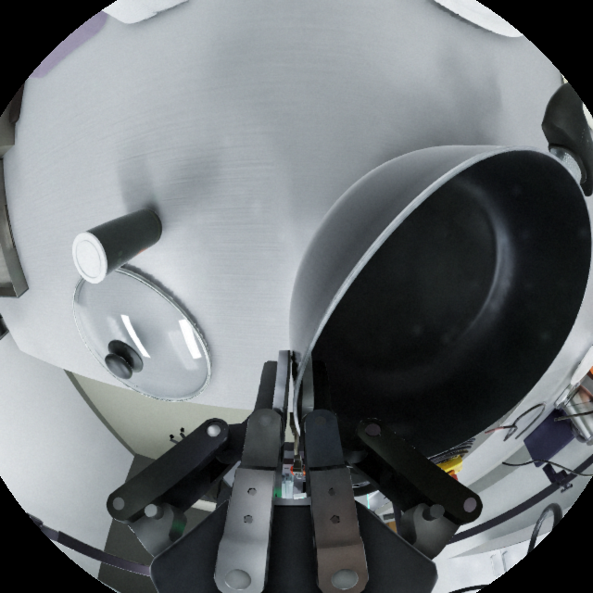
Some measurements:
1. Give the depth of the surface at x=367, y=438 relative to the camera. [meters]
0.070m.
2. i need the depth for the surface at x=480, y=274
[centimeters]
18.8cm.
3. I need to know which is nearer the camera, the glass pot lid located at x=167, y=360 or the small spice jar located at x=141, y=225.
The small spice jar, I think.
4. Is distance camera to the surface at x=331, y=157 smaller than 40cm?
yes
